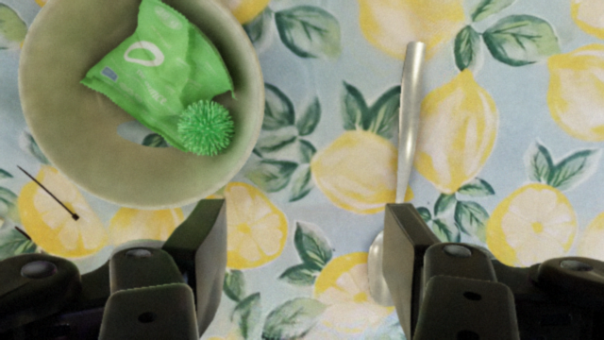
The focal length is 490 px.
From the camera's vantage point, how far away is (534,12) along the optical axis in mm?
358

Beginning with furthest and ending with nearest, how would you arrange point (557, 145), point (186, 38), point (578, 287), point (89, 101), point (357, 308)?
1. point (357, 308)
2. point (557, 145)
3. point (89, 101)
4. point (186, 38)
5. point (578, 287)

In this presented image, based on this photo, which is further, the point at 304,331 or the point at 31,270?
the point at 304,331

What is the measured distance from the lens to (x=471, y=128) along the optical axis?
0.381m

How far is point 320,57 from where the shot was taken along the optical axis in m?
0.361

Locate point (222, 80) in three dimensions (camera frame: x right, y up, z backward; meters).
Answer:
(-0.053, 0.060, -0.331)

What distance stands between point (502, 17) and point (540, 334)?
1.061 ft

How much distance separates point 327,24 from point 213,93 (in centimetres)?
9.6

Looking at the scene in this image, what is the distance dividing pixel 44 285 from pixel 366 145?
31.6 centimetres

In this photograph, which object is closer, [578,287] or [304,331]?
[578,287]

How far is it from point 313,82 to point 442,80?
9.6cm

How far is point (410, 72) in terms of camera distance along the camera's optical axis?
36.3 cm

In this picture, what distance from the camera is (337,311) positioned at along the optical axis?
0.422m

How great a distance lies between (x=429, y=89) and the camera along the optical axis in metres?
0.372

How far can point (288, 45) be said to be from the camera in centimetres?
35.7

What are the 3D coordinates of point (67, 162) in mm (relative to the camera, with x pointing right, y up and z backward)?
(-149, 4, -315)

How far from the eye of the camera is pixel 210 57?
327 millimetres
